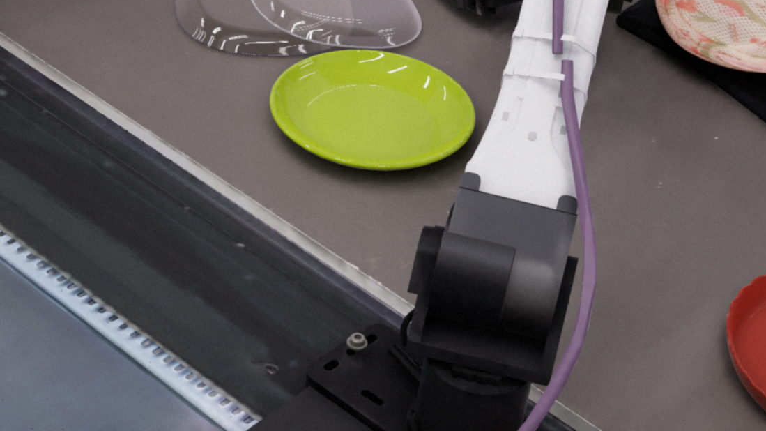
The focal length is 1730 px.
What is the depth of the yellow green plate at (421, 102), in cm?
129.8
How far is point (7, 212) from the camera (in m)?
1.144
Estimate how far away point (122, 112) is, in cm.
126.8
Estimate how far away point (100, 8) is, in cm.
138.3
